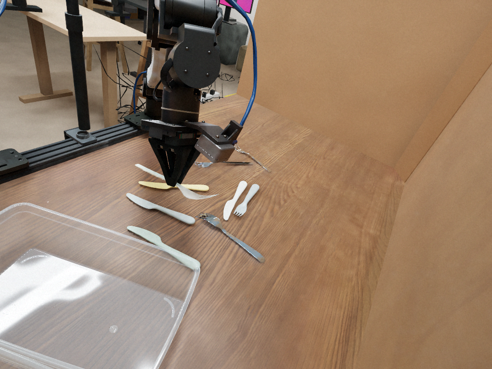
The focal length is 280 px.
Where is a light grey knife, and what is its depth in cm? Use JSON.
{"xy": [148, 204], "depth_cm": 64.0}
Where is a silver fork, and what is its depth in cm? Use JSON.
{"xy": [211, 218], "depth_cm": 64.0}
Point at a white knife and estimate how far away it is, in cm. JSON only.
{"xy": [229, 208], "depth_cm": 69.9}
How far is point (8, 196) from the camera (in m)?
0.574
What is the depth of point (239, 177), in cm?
82.6
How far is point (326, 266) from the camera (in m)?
0.633
